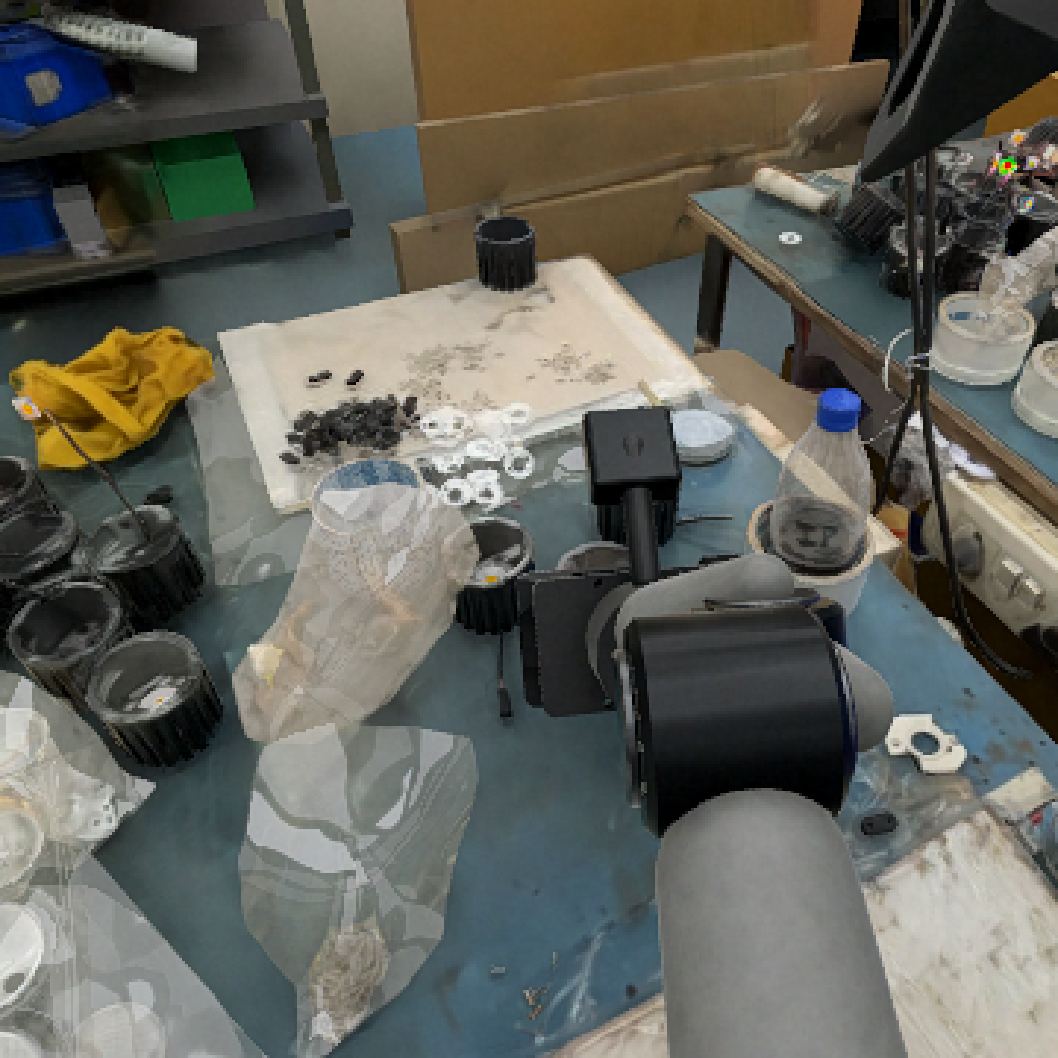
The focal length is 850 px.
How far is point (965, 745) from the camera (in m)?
0.525
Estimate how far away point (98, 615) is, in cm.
54.8
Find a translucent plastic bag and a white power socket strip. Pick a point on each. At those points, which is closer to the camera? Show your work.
Translucent plastic bag: at (383, 618), depth ≈ 48.5 cm
White power socket strip: at (1035, 603), depth ≈ 71.3 cm
Comparison: 48.5 < 71.3
Closer to the camera: translucent plastic bag
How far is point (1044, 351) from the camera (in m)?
0.764
